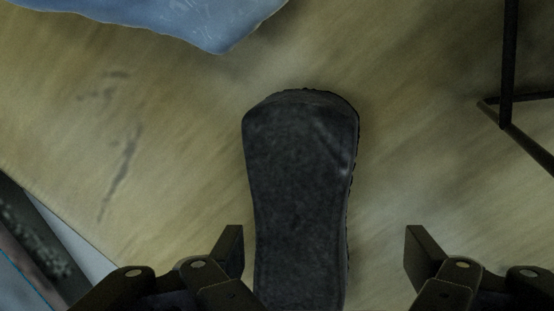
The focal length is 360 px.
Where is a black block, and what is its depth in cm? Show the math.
Pixel: (295, 153)
Endpoints: (252, 203), (348, 198)
Size in pixels = √((348 - 252)² + (203 - 198)²) = 96 px
True size ≈ 4.6 cm
Depth = focal length · true size / size in pixels = 360 · 4.6 / 96 = 17.2 cm
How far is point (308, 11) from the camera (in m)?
0.160
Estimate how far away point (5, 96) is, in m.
0.203
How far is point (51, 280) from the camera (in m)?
0.295
